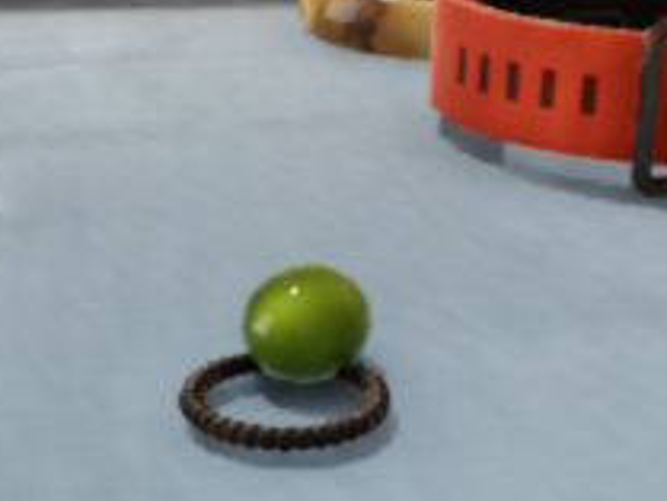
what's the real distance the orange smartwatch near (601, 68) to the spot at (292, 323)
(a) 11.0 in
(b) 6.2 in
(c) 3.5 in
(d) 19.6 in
c
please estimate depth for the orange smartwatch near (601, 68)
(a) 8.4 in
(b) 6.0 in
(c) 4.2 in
a
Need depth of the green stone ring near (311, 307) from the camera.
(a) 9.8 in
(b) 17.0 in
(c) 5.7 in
c
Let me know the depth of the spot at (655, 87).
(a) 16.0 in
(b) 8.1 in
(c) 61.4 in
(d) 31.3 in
b
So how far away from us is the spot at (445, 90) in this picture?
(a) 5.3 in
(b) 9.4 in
b
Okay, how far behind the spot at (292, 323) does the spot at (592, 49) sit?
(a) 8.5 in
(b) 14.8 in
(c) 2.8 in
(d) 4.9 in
c
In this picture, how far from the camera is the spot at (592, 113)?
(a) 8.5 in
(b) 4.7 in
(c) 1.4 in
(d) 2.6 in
a
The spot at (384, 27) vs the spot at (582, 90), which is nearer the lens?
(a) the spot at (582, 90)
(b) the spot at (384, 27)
a
